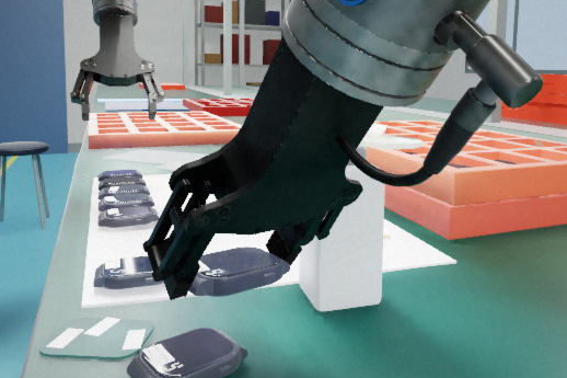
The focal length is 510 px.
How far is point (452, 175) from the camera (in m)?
0.492
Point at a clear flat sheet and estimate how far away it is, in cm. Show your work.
Position in the image: (94, 344)
Edge pixels: (48, 338), (147, 338)
Apparent size = 147 − 48 = 99 px
Actual size ≈ 5.7 cm
Distance = focal length × actual size / apparent size = 510 × 5.7 / 99 = 29.4 cm
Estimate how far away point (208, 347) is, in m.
0.271
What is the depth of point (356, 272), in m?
0.341
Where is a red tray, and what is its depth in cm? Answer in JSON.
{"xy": [208, 128], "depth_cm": 111.3}
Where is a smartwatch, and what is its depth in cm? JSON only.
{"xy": [215, 283], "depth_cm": 24.6}
